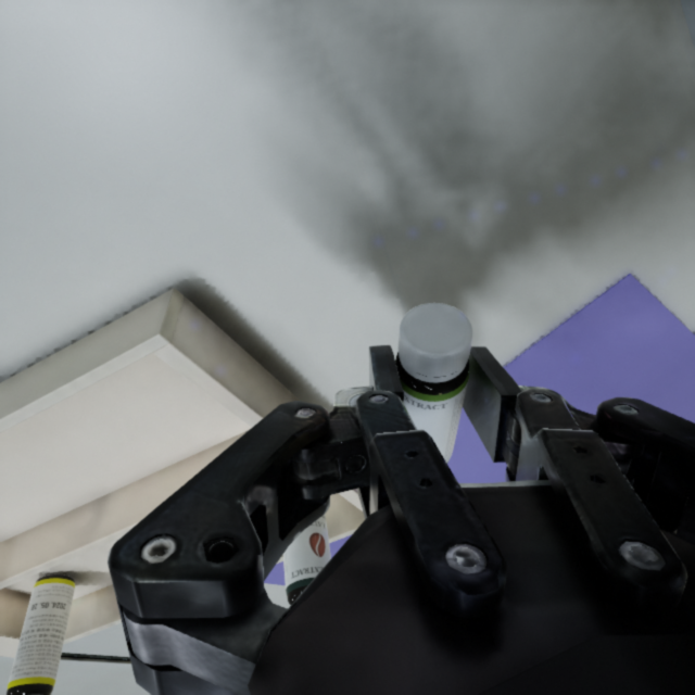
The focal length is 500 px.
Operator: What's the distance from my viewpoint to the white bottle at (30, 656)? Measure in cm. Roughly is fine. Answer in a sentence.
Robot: Relative to the camera, the white bottle at (30, 656) sits at a depth of 28 centimetres.
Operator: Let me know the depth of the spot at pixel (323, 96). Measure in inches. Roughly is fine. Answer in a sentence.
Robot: Looking through the camera, the spot at pixel (323, 96) is about 6 inches away.
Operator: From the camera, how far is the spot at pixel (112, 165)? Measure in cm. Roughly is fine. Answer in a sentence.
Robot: The distance between the lens and the spot at pixel (112, 165) is 15 centimetres.
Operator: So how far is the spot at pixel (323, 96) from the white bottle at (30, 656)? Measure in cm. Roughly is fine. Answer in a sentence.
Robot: The real-world distance between the spot at pixel (323, 96) and the white bottle at (30, 656) is approximately 33 centimetres.
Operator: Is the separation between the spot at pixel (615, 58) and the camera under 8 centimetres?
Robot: Nope.
